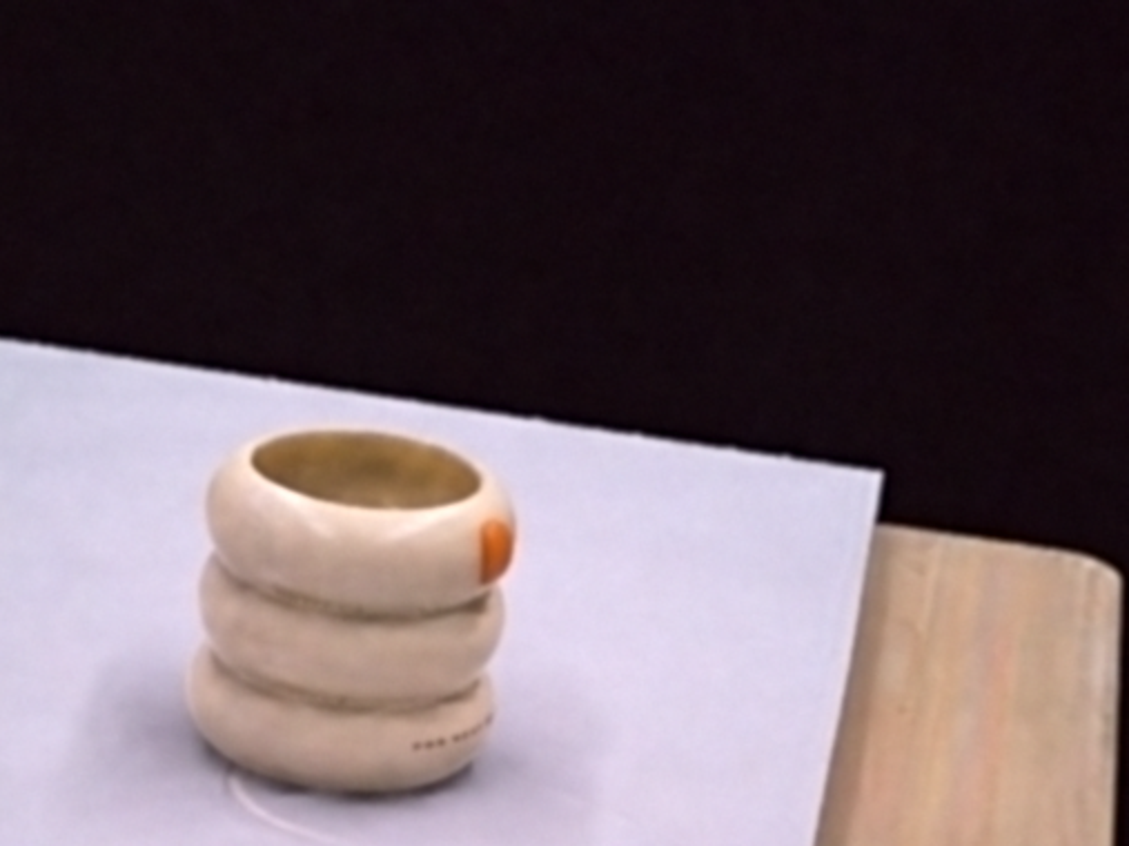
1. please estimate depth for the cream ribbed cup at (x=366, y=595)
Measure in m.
1.74
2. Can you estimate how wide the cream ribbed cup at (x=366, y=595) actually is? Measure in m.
0.10
